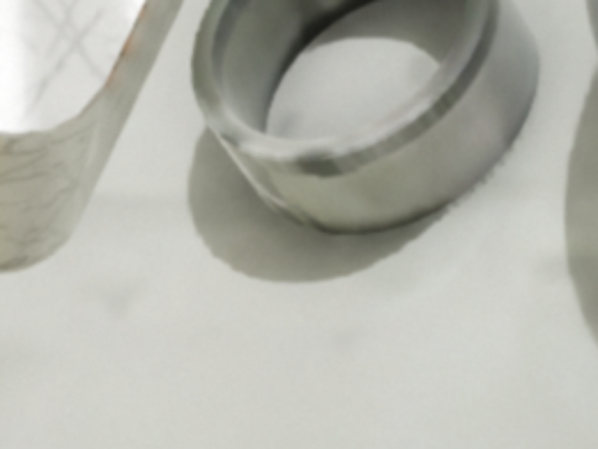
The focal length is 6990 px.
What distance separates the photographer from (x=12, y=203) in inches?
17.81

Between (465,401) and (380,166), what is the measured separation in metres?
0.021

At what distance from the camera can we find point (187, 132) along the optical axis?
59.9 centimetres

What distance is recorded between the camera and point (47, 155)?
0.447 meters

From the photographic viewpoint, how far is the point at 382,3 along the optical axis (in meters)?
0.599

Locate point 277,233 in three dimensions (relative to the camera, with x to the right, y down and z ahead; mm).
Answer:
(-2, 1, 589)

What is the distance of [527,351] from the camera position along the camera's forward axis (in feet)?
1.871

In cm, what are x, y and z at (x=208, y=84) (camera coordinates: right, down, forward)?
(-0.8, -1.2, 58.5)

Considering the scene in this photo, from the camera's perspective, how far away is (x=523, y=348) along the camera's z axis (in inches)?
22.47

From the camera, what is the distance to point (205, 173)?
59.6cm

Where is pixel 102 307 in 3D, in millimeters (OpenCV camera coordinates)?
(-17, 7, 592)

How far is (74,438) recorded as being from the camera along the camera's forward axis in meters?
0.585

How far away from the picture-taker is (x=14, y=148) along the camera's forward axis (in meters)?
0.445
